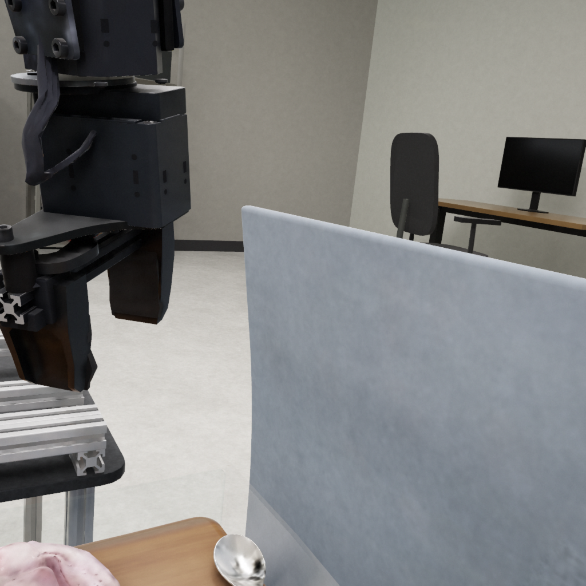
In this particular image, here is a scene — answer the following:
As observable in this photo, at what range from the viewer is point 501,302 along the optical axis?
0.938 ft

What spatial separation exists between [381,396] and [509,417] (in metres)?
0.086

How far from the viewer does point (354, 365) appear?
37.4cm

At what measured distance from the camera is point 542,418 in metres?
0.274

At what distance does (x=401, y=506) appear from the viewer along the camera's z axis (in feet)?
1.156

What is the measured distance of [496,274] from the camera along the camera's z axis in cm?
28.7

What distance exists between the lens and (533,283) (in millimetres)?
273

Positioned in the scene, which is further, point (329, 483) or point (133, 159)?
point (329, 483)

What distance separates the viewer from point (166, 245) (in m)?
0.260

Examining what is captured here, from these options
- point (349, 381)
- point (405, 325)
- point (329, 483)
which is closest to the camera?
point (405, 325)

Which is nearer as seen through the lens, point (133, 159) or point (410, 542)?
point (133, 159)

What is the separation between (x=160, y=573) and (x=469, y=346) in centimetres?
19.4

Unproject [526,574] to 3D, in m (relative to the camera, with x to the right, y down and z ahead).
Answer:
(0.110, 0.132, 0.285)

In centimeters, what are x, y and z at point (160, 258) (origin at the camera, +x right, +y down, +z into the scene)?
(-5.6, -1.5, 25.8)

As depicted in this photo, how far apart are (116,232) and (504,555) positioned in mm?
236

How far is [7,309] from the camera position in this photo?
0.621 feet

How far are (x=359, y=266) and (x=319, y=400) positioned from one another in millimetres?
105
